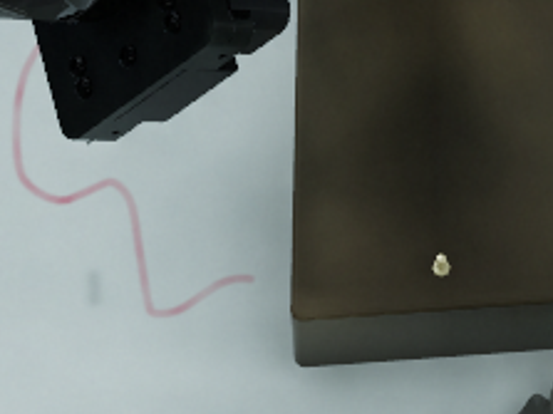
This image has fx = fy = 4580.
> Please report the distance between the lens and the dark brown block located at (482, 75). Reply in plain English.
It's about 1.22 meters away.
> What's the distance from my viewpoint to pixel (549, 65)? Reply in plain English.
Close to 1.22 meters.
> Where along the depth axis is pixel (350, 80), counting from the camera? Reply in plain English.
It's about 1.22 meters away.
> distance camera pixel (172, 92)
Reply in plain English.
Roughly 1.14 meters from the viewpoint.
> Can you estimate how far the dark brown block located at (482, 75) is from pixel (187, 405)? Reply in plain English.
It's about 0.12 meters.
